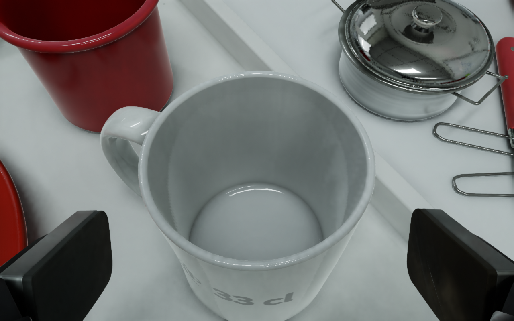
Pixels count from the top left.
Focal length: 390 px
Lining up the fingers on the steel lidded low pot at (x=392, y=95) means moving them 8.6 cm right and 2.8 cm up.
Relative to my fingers, pixel (x=10, y=143) is on my left.
Along the gripper's pointing direction, the white mug at (x=234, y=206) lies ahead of the fingertips by 9.4 cm.
Compared with the jaws, the white mug at (x=234, y=206) is off to the left.
